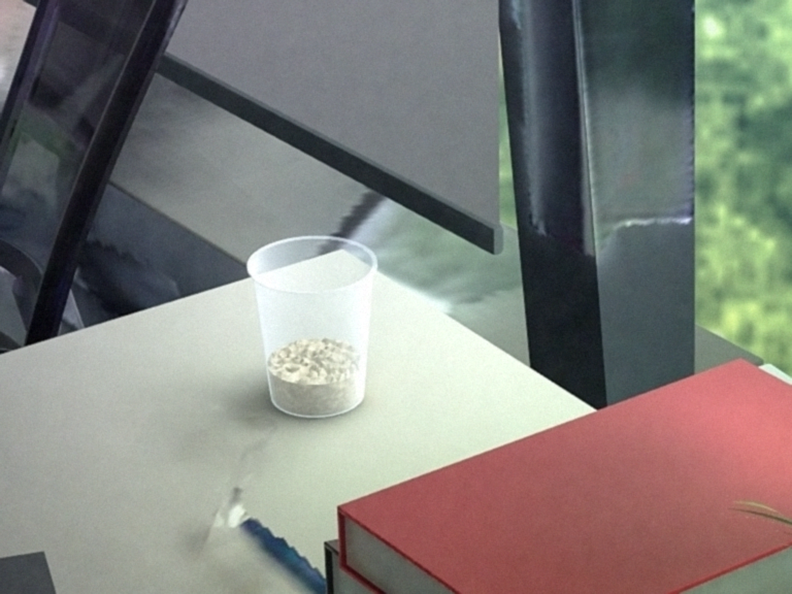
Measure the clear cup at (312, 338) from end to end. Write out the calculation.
True size ≈ 11.3 cm
Edge pixels: (312, 236), (312, 417)
Apparent size = 417 − 236 = 181 px
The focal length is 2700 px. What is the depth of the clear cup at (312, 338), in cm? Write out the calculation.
Depth = focal length × true size / apparent size = 2700 × 11.3 / 181 = 168.6 cm
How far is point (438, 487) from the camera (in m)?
1.379
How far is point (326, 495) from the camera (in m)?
1.572
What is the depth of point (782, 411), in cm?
144.1
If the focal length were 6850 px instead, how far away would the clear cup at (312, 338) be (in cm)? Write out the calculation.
Depth = focal length × true size / apparent size = 6850 × 11.3 / 181 = 427.7 cm
